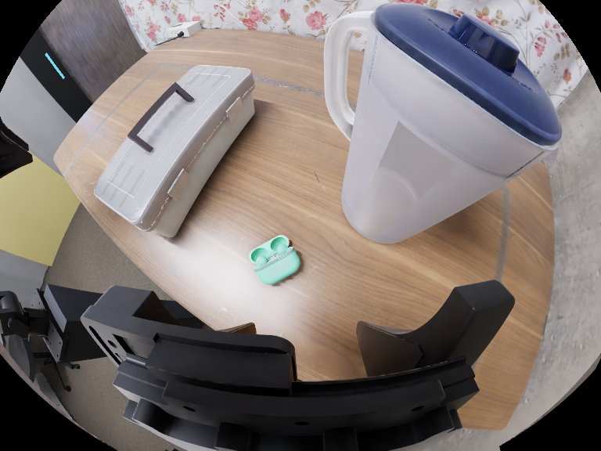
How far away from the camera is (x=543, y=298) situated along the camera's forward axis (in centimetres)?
26.9

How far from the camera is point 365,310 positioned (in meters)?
0.288

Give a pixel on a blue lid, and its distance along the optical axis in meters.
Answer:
(484, 51), 0.073 meters

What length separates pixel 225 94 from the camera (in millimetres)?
293

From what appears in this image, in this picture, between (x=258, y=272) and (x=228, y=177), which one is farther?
(x=228, y=177)

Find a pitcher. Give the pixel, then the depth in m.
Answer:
[388,183], 0.176 m

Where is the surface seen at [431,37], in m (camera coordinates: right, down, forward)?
(0.066, -0.095, 0.073)

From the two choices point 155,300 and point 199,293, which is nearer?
point 155,300

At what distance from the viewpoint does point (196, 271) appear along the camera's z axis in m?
0.307

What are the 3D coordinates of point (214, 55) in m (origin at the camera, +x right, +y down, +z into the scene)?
(-0.252, -0.498, 0.502)

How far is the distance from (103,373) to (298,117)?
6.321 feet

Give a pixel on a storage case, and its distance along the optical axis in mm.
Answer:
[190, 138], 265 mm

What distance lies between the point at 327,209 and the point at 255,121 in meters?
0.225

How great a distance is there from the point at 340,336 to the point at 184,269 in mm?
246

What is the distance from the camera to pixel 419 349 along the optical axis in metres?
0.064

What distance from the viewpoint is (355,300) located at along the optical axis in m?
0.293

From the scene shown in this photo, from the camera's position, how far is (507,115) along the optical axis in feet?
0.211

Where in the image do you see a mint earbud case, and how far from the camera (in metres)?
[275, 266], 0.284 metres

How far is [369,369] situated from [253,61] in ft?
2.145

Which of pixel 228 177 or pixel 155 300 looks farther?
pixel 228 177

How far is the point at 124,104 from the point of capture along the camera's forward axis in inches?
17.93
